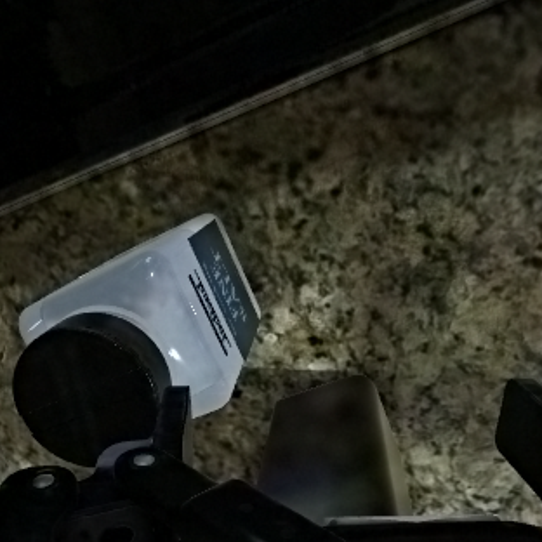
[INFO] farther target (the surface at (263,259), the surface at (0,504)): The surface at (263,259)
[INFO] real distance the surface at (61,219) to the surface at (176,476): 29.0 cm
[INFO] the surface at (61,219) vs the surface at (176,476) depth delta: 26.0 cm
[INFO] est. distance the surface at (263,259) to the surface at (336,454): 13.1 cm
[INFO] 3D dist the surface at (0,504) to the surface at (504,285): 31.0 cm
